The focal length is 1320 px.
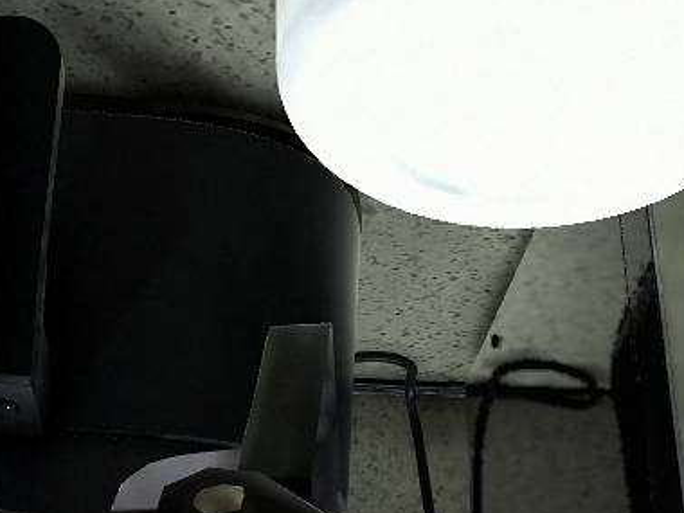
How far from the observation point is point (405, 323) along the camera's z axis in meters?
0.749

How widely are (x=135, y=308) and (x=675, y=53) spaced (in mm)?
334

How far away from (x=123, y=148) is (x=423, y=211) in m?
0.314

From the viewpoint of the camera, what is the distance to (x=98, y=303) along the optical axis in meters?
0.503

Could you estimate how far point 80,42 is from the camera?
539mm

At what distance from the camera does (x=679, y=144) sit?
8.69 inches

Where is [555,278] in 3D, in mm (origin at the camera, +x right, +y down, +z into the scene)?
(93, 9, 567)

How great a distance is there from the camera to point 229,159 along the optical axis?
54.3 centimetres

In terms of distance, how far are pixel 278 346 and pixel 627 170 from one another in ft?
0.329

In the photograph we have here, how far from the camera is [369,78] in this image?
0.208 metres

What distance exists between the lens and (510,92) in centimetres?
21.0

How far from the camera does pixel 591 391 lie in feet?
1.639

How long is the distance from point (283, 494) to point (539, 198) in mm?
131

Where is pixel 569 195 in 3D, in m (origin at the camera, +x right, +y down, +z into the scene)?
(0.041, -0.011, 0.235)

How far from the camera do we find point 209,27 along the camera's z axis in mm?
529

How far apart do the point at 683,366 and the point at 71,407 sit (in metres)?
0.218

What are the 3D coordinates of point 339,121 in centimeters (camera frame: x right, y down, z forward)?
(0.0, -2.2, 21.7)

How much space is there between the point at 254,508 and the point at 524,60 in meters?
0.110
